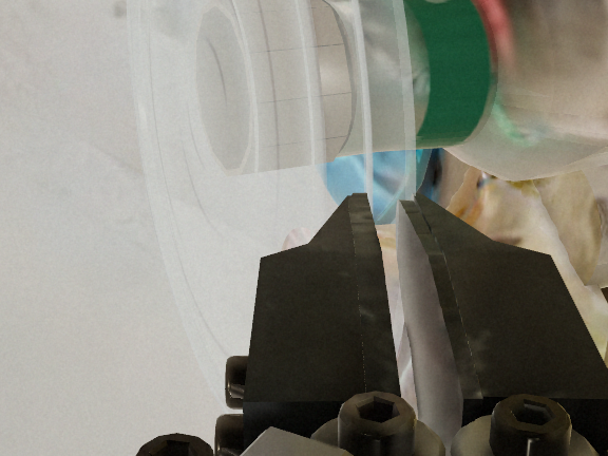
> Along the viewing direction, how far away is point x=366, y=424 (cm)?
The depth is 6.3 cm.
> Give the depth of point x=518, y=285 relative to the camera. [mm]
That's 92 mm.
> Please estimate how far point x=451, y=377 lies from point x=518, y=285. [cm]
About 1.5 cm apart.
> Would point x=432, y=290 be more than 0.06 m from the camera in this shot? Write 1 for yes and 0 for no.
1
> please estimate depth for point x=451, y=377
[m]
Point x=451, y=377 sits about 0.082 m away.
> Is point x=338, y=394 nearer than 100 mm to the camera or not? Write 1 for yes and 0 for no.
1
